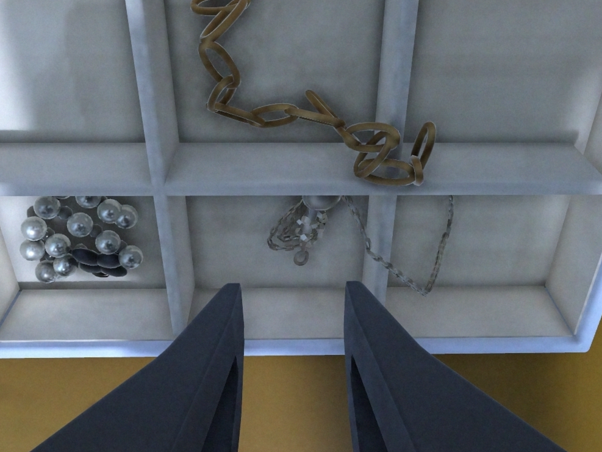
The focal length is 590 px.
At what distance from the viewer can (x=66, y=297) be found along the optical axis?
0.154 m

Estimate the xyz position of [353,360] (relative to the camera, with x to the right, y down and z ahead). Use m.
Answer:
(0.010, 0.025, 0.109)

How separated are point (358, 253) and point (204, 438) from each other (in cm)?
8.1

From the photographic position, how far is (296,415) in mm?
191

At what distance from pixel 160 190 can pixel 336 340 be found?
0.055m

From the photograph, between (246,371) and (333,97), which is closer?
(333,97)

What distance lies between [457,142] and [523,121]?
0.59 inches

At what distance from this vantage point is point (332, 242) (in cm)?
15.0

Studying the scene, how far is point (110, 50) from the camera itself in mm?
123

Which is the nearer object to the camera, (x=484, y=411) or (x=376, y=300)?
(x=484, y=411)

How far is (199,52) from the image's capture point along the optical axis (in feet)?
0.354

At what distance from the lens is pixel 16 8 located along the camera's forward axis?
11.8cm

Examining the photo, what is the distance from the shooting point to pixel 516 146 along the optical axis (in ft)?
0.440

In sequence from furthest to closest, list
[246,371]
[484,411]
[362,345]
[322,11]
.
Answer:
[246,371], [322,11], [362,345], [484,411]

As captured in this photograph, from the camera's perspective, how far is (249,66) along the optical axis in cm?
12.5

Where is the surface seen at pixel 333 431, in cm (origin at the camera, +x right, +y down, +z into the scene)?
(1.1, 6.7, 19.5)

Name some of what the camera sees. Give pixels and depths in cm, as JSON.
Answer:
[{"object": "silver necklace", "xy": [305, 240], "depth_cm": 14.5}, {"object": "gold link chain", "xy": [412, 167], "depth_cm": 11.1}]
